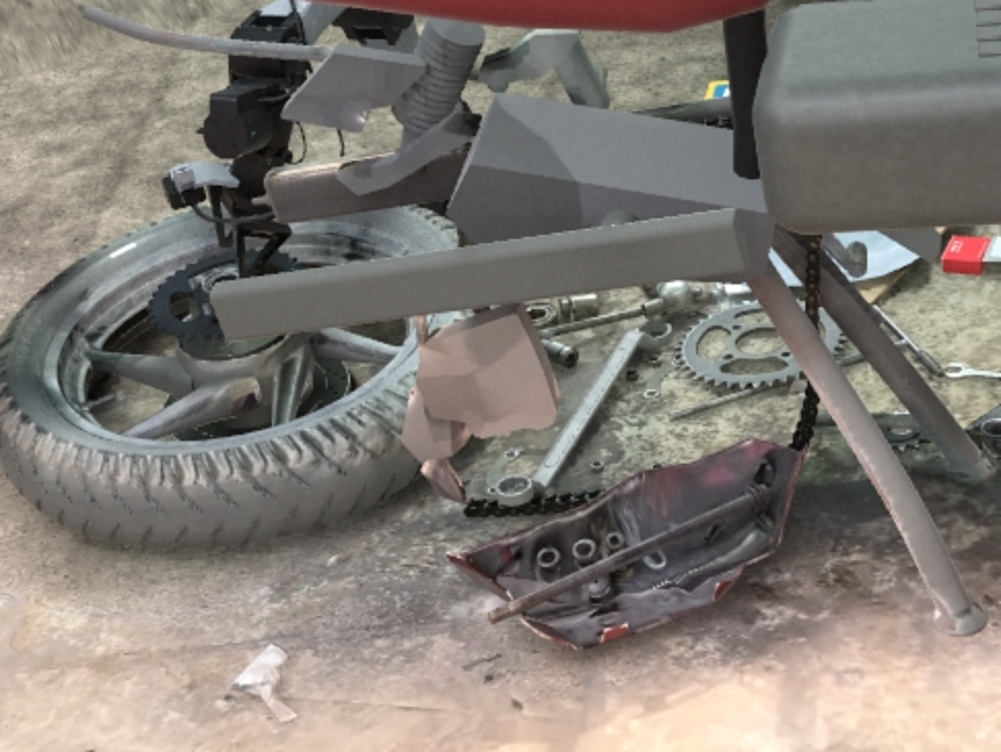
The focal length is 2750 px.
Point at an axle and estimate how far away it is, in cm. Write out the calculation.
Pixel: (758, 497)
Edge pixels: (492, 609), (768, 492)
Apparent size = sqrt((768 - 492)^2 + (609 - 492)^2) = 300 px
True size ≈ 31.5 cm
Distance from the camera = focal length * true size / apparent size = 2750 * 31.5 / 300 = 288.8 cm
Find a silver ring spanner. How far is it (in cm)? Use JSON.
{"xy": [534, 485], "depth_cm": 296.1}
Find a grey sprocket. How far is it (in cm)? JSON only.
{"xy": [709, 369], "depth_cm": 310.7}
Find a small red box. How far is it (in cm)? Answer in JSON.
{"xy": [969, 260], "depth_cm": 317.4}
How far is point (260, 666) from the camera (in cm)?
282.5
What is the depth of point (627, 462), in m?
3.012
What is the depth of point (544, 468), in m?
3.012
